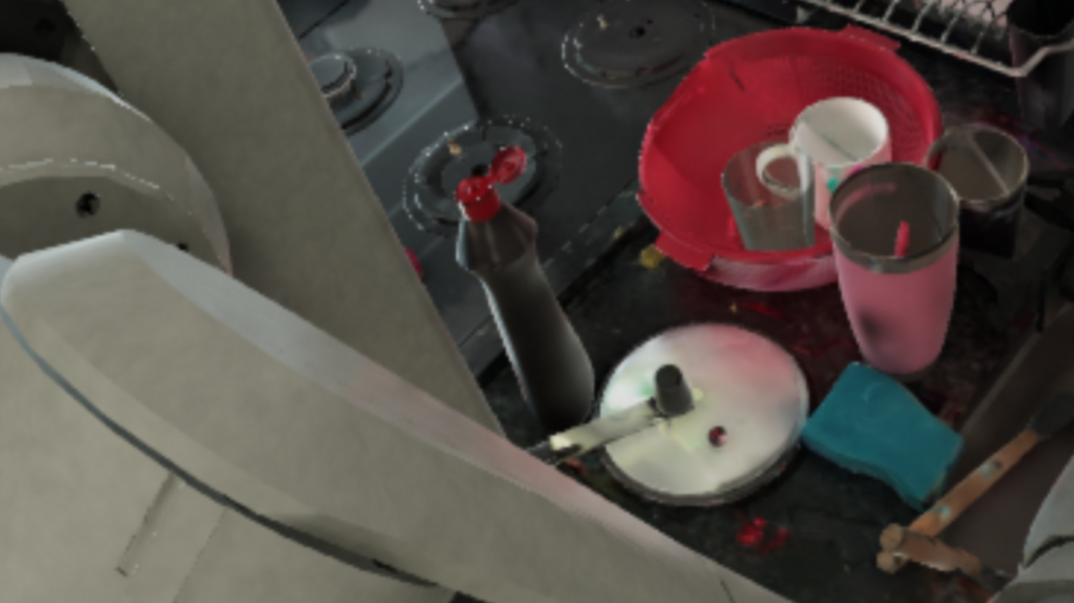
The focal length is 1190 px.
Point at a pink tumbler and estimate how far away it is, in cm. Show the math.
Position in the image: (866, 233)
Edges: (839, 272), (956, 272)
Span in the image = 956 - 839 = 117 px
Physical span ~ 8.3 cm
Distance = focal length * physical span / span in the image = 1190 * 8.3 / 117 = 84.4 cm
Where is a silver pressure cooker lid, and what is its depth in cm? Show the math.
Position in the image: (628, 427)
Edges: (627, 487), (776, 338)
Span in the image = sqrt((776 - 627)**2 + (487 - 338)**2) = 211 px
Physical span ~ 17.3 cm
Distance = focal length * physical span / span in the image = 1190 * 17.3 / 211 = 97.6 cm
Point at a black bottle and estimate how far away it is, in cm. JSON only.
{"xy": [534, 339], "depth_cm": 87.0}
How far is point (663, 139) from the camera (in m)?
1.041
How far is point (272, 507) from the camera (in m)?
0.194
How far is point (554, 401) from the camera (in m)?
0.916
